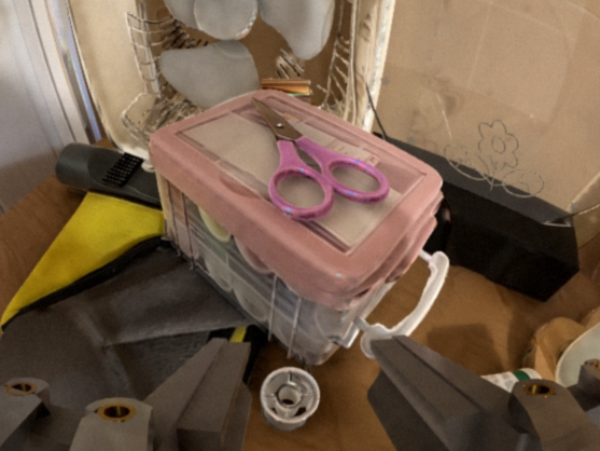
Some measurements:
distance from camera to the pink handled scissors at pixel 290,153 = 14 cm.
more distant of the thread spool at pixel 287,384 / pixel 552,352 = Pixel 552,352.
viewer distance to the white air cooler fan at pixel 108,22 = 20 cm.
pixel 379,223 z-depth = 13 cm.
closer one (pixel 191,300, pixel 417,363) = Pixel 417,363.
viewer distance to pixel 396,360 = 8 cm.
pixel 288,235 depth (from camera) = 12 cm.
camera-to-pixel 215,282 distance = 19 cm.
